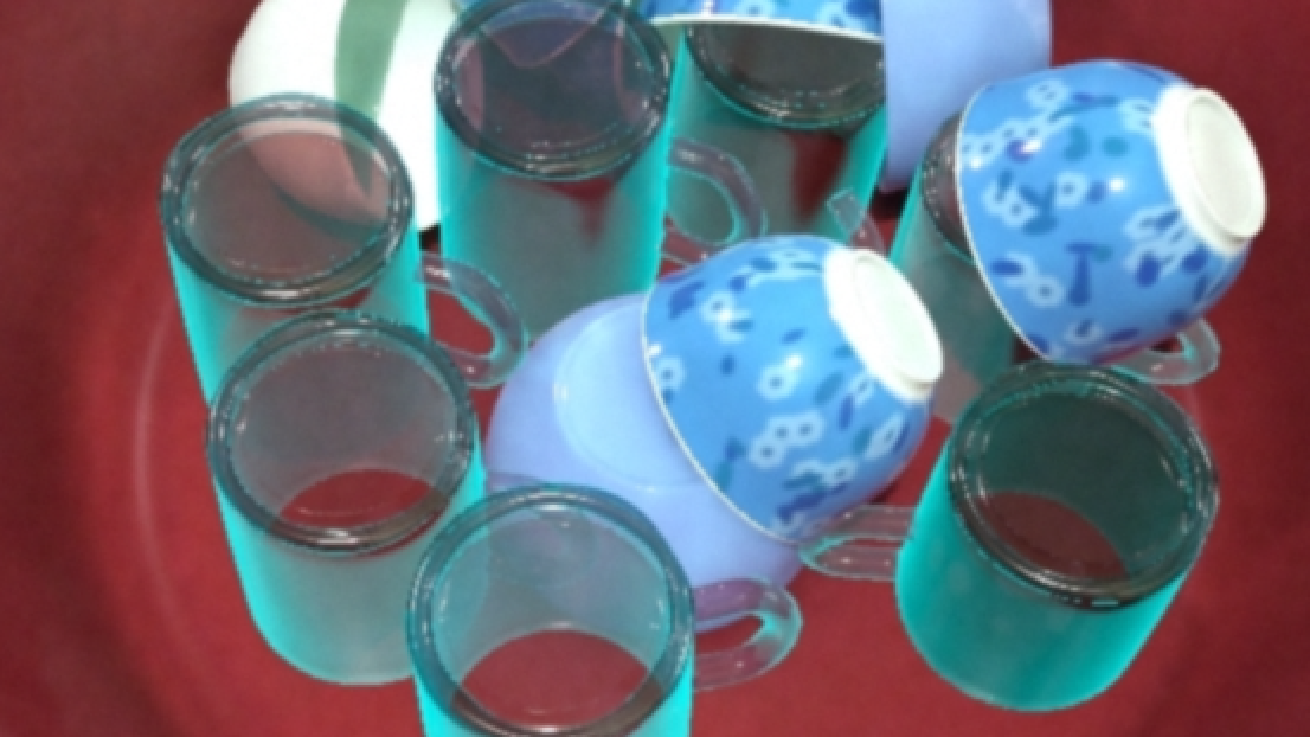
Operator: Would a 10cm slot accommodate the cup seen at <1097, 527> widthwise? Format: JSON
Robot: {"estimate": true}
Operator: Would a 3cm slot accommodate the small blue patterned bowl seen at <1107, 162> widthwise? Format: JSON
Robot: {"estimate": false}
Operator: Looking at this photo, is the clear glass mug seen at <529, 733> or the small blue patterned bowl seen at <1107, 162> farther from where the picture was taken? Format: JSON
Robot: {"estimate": "small blue patterned bowl"}
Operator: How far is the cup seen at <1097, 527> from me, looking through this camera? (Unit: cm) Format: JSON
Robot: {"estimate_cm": 38.4}
